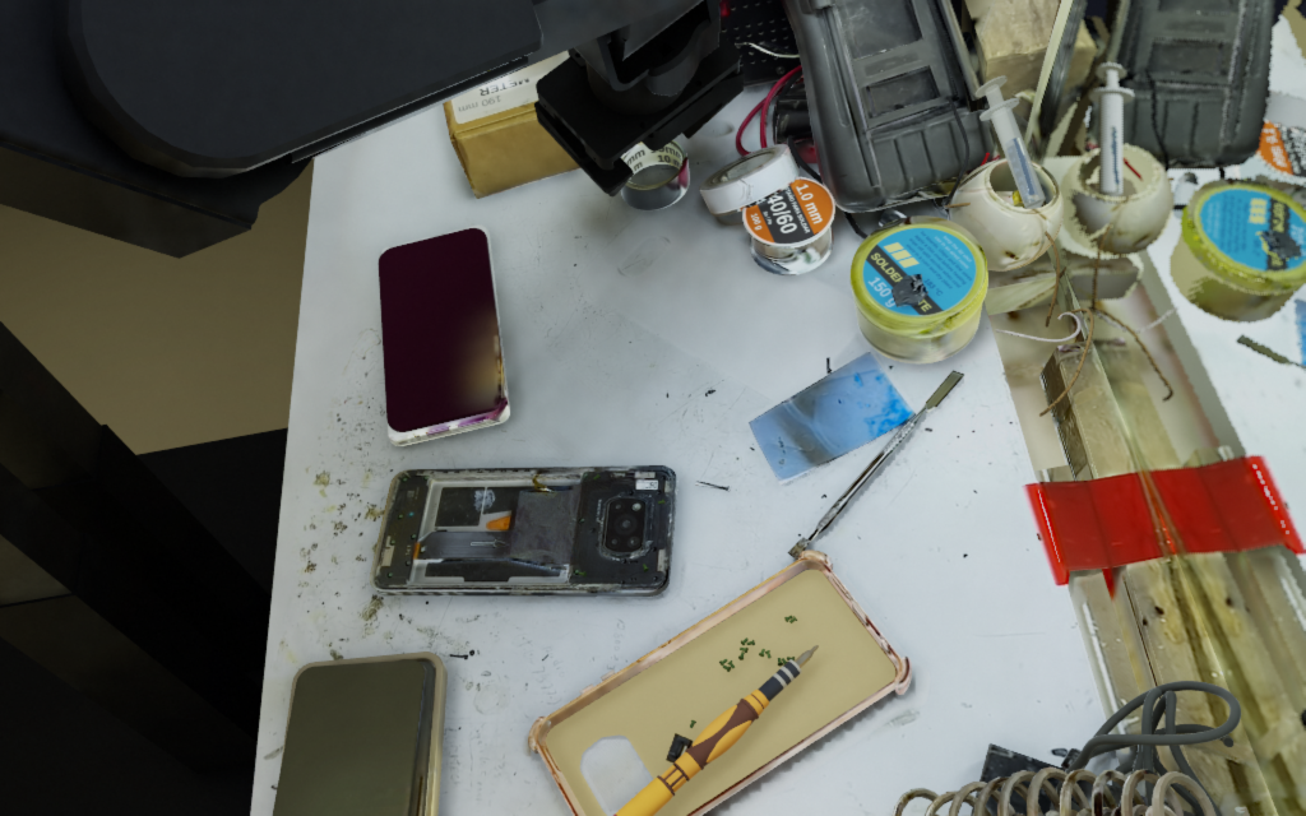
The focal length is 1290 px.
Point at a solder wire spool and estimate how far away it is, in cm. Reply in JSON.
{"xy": [786, 227], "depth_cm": 76.3}
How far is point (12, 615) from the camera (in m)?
0.910
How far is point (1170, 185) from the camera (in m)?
0.602
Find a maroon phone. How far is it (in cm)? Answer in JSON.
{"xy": [425, 390], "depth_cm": 76.3}
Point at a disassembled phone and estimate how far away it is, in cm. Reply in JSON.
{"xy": [431, 539], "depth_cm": 71.2}
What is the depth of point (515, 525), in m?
0.707
